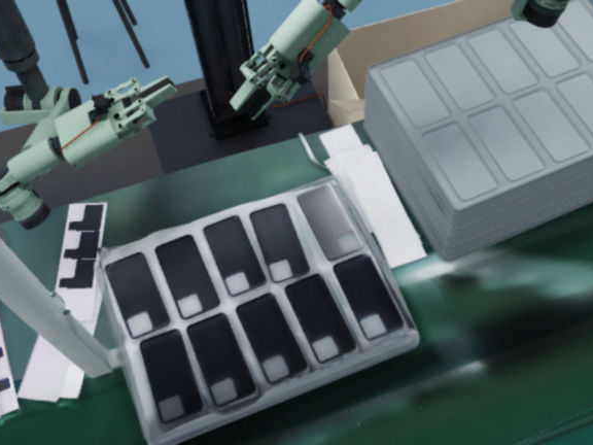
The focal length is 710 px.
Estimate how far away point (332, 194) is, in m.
1.486
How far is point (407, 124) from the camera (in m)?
1.393
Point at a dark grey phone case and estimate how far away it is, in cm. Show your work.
Position in the image: (273, 237)
Endpoints: (260, 249), (297, 236)
Span in the image = sqrt((297 - 260)^2 + (249 - 236)^2) = 39 px
True span: about 7.9 cm
Depth = focal length * true span / span in the image = 710 * 7.9 / 39 = 143.8 cm
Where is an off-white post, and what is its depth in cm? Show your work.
Position in the image: (25, 292)
Endpoints: (1, 300), (31, 271)
Span in the image = sqrt((31 - 1)^2 + (300 - 271)^2) = 42 px
True span: about 5.8 cm
Depth = focal length * true span / span in the image = 710 * 5.8 / 42 = 98.0 cm
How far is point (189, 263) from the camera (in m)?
1.411
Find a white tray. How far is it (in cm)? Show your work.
Position in the image: (155, 431)
Endpoints: (117, 352), (388, 265)
Span in the image = sqrt((388 - 117)^2 + (352 - 265)^2) = 285 px
True span: about 54.5 cm
Depth = focal length * true span / span in the image = 710 * 54.5 / 285 = 135.8 cm
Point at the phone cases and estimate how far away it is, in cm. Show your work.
Position in the image: (318, 211)
Endpoints: (312, 230), (346, 213)
Span in the image = sqrt((346 - 312)^2 + (230 - 213)^2) = 38 px
True span: about 8.2 cm
Depth = focal length * true span / span in the image = 710 * 8.2 / 38 = 153.2 cm
